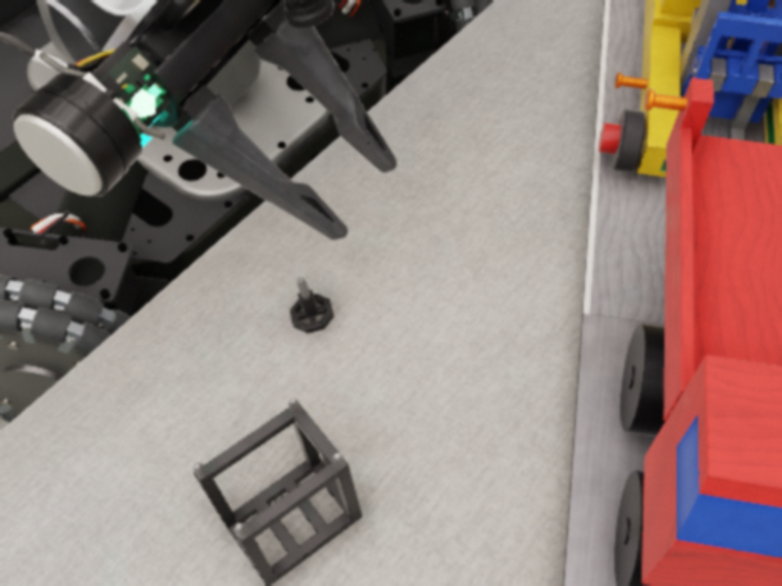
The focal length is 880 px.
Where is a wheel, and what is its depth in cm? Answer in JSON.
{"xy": [626, 154], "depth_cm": 42.5}
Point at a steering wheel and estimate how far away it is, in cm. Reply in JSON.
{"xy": [310, 307], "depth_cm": 41.3}
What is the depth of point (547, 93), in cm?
50.5
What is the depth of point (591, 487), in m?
0.353
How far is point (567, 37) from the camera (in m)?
0.538
